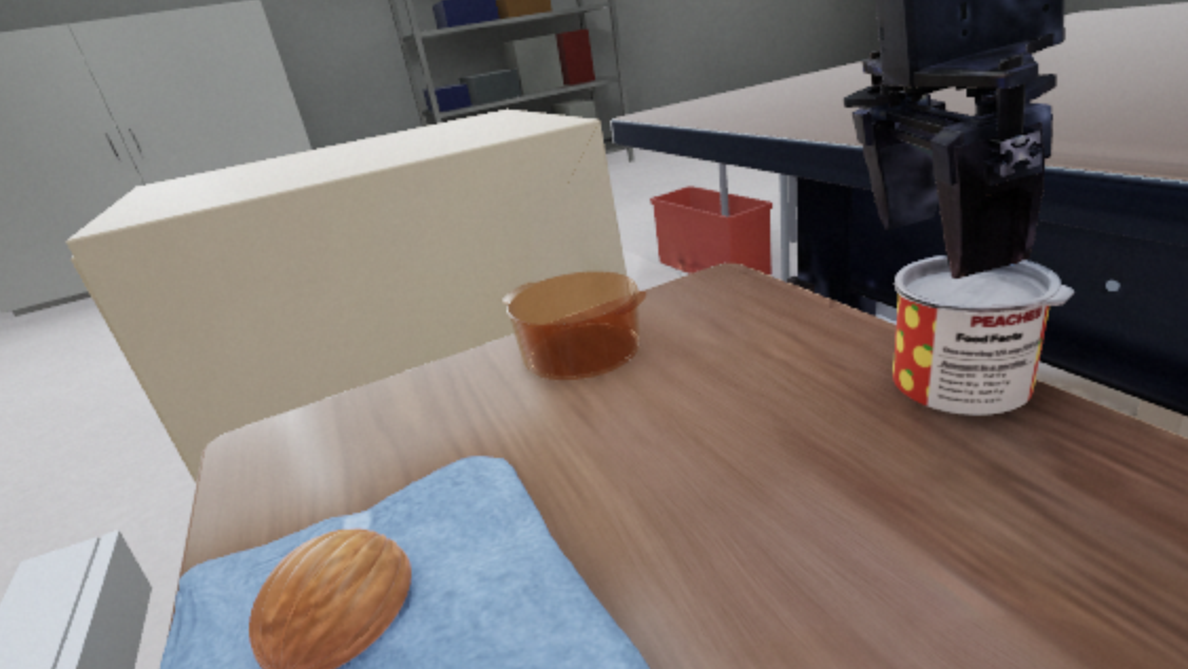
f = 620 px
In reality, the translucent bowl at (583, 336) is 7.7 cm wide.
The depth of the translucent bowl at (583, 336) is 36.3 cm.
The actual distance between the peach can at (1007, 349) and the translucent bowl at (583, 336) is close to 20.8 cm.
